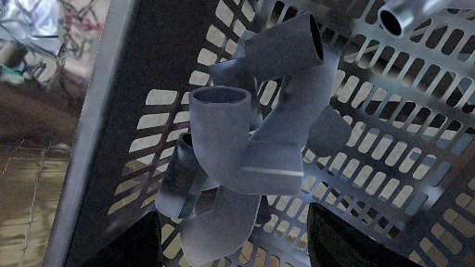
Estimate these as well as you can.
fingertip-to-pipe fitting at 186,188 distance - 12.9 centimeters
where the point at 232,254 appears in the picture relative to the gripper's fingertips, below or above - Below
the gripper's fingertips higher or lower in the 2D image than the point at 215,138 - Lower
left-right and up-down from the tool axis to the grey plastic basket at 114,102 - Left by 6.4 centimeters and up by 3.7 centimeters
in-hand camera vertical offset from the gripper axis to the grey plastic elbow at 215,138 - Up by 0.3 centimeters
